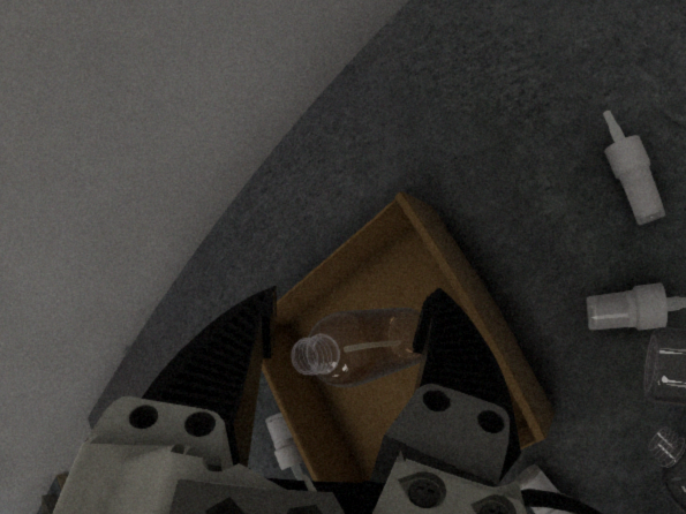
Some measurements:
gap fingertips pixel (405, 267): 15.1 centimetres.
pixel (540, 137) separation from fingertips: 18.2 centimetres.
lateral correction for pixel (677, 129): 19.8 centimetres right.
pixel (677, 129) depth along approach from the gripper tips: 8.3 centimetres.
